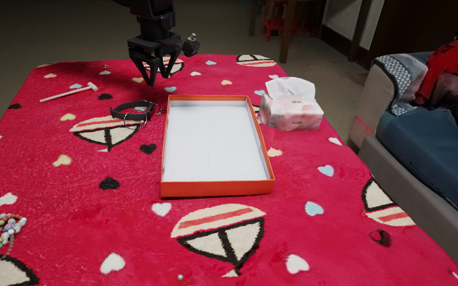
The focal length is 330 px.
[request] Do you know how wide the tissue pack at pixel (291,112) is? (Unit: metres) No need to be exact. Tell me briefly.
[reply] Roughly 0.14 metres.
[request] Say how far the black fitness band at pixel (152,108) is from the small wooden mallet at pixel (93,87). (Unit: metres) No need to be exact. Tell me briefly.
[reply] About 0.20 metres, straight-line.
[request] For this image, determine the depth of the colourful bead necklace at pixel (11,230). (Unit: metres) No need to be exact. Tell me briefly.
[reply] Roughly 0.45 metres.
